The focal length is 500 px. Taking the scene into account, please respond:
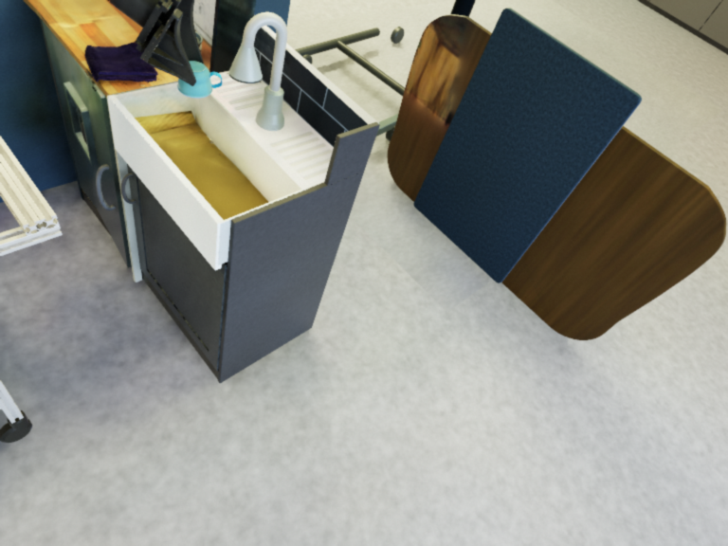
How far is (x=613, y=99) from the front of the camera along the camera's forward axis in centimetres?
110.6

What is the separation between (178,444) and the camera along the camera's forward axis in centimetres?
103.5

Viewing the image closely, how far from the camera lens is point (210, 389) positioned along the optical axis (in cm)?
112.4

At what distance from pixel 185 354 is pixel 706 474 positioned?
137.8 centimetres

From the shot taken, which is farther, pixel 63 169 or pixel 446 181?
pixel 446 181

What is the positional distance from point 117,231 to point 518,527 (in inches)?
44.37

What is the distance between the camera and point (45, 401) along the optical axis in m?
1.019

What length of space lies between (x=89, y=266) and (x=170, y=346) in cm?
30.2

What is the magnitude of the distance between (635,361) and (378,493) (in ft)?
3.041

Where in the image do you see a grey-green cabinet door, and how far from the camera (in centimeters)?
(102, 190), 112.9 centimeters

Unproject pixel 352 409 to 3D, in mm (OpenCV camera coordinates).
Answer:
(-28, 323, 1181)

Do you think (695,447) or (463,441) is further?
(695,447)

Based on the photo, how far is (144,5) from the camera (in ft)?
2.412

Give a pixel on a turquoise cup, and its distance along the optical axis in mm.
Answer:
(205, 75), 831 mm

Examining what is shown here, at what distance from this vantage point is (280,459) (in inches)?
42.06

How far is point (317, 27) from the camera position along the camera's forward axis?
7.556 feet

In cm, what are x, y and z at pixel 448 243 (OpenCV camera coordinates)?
(27.6, -9.7, 162.7)

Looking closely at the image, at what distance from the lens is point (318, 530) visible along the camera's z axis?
1.002m

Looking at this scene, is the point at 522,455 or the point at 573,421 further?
the point at 573,421
